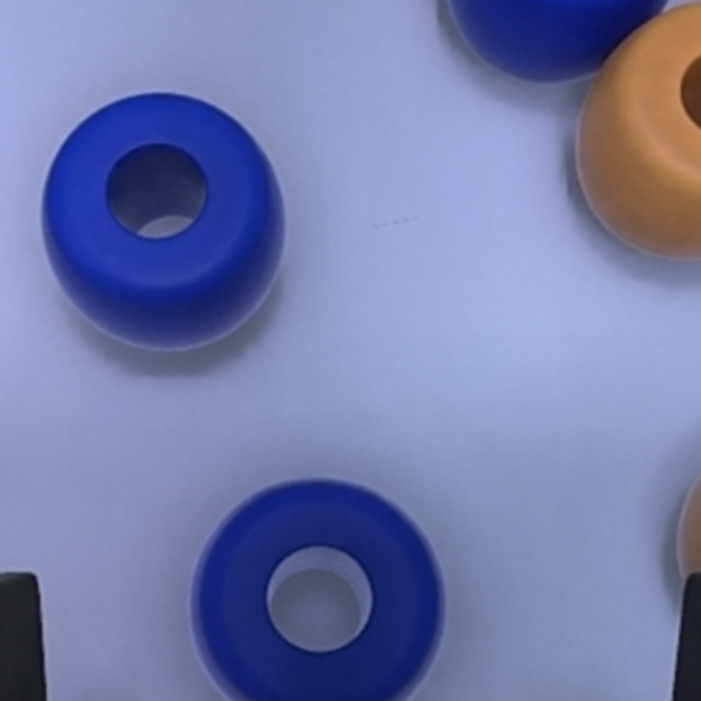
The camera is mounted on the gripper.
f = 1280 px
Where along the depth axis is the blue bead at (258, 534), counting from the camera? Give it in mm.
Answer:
131 millimetres.
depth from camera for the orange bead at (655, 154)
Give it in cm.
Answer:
14.5 centimetres.
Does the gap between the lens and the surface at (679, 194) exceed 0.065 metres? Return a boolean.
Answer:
True
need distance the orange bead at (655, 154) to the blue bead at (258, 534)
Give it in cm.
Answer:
6.1 centimetres.
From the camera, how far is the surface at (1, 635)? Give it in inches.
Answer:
3.3 inches.
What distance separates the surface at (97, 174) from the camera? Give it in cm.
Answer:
14.1 centimetres.
